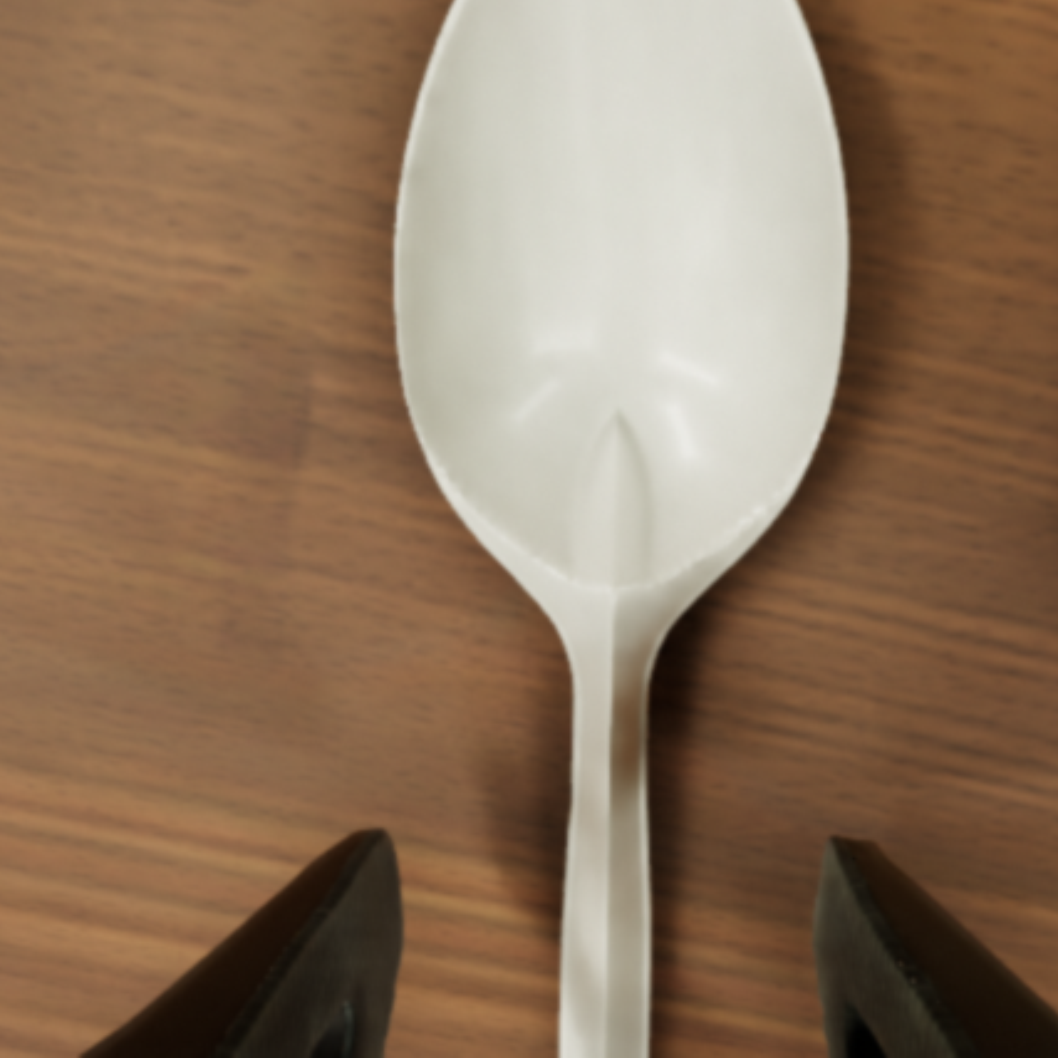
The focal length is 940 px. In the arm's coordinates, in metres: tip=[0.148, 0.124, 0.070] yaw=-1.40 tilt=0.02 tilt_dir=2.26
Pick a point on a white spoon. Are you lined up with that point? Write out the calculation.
White spoon: at (603, 253)
Where the gripper would land: (611, 846)
Error right in the image ~ -0.001 m
Error up in the image ~ 0.060 m
Image right, in the arm's axes = (cos(yaw), sin(yaw)) = (cos(-1.40), sin(-1.40)) = (0.170, -0.985)
Image up, in the arm's axes = (-sin(yaw), cos(yaw)) = (0.985, 0.170)
Move = error right * image right + error up * image up = -0.001 * (0.170, -0.985) + 0.060 * (0.985, 0.170) = (0.059, 0.011) m
New position = tip + move = (0.148, 0.124) + (0.059, 0.011) = (0.207, 0.135) m
Length of the move = sqrt(0.059**2 + 0.011**2) = 0.060 m
Lined up (within 0.02 m)? 0.060 >= 0.02, so no
